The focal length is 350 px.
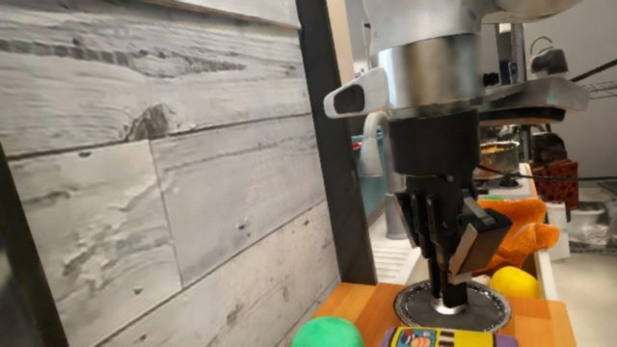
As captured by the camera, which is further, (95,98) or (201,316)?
(201,316)

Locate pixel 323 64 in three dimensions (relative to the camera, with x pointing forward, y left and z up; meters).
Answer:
(0.415, -0.018, 0.130)

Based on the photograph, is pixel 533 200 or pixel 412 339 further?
pixel 533 200

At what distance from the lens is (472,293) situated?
13.52 inches

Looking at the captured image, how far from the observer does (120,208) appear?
0.716ft

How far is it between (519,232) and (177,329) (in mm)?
506

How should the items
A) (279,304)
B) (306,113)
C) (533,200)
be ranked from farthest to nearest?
(533,200) > (306,113) > (279,304)

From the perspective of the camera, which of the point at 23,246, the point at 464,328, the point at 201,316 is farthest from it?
the point at 464,328

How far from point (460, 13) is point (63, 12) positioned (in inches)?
10.05

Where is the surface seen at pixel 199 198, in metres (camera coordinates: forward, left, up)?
(0.272, 0.085, -0.019)

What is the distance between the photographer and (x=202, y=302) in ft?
0.880

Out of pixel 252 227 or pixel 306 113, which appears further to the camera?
pixel 306 113

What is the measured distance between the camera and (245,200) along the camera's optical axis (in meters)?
0.319

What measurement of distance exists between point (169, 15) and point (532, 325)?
41.6cm

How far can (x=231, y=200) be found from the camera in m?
0.304

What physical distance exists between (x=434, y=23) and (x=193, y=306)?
0.887ft

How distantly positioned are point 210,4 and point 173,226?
0.183 meters

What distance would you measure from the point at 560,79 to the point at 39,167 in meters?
0.341

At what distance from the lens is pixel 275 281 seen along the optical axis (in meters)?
0.348

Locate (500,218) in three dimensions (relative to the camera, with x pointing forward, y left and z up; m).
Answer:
(0.255, -0.140, -0.033)

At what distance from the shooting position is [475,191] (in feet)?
0.894

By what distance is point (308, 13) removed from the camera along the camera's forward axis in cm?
41.0

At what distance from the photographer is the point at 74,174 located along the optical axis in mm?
197
